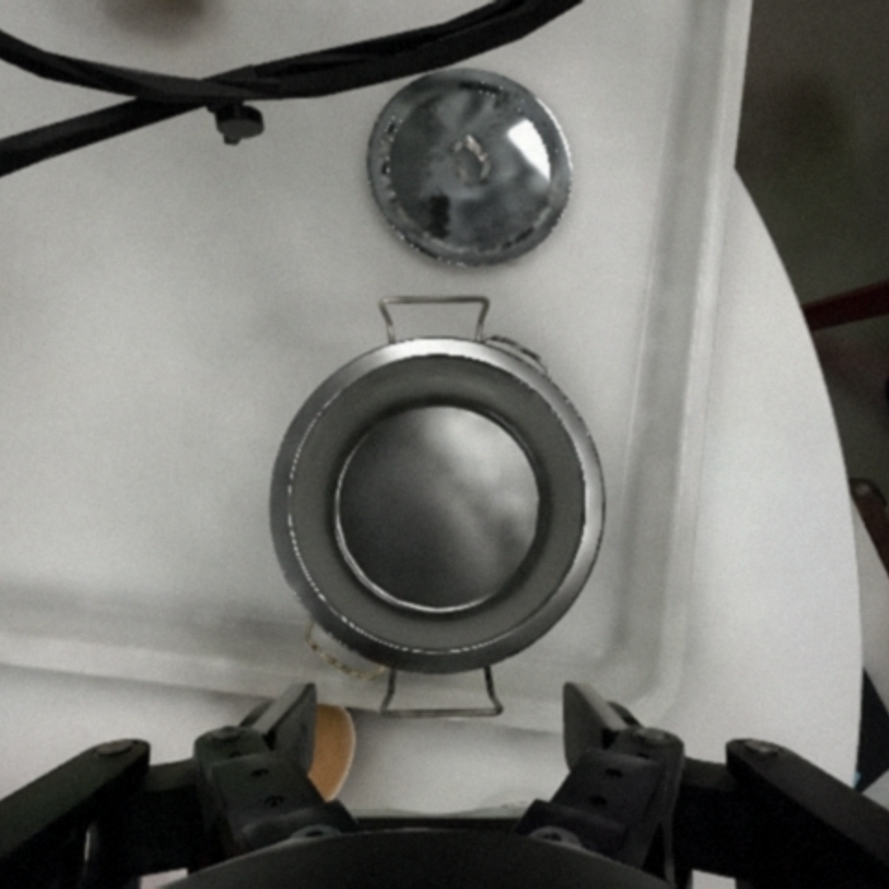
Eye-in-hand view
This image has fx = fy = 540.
Left or right of the claw is the spot at (30, 762)?
Left
From the wrist camera view, how far is the shallow metal pot located at (452, 454) from the fingertips?
About 8.9 cm
Which way is the spot at (199, 478), left or right of the gripper jaws?
Left
I want to know how far the spot at (199, 478) is from the camera.
About 24.5 cm
What's the distance to the spot at (30, 762) from the camera position?
About 23.3 cm
